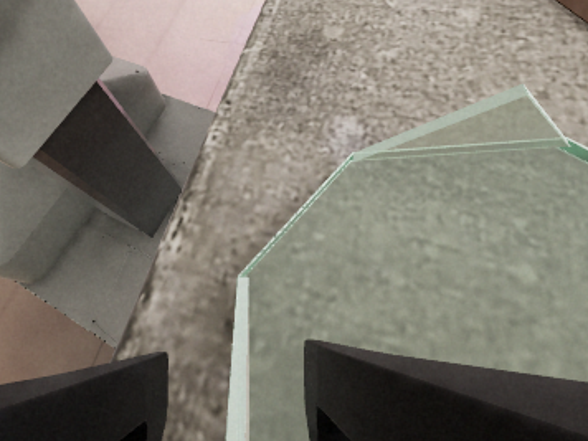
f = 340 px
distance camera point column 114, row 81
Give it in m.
0.573 m
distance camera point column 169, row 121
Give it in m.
0.719 m
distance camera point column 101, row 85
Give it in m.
0.366 m
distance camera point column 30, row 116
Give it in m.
0.284 m
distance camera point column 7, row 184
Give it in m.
0.482 m
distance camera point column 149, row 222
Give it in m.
0.608 m
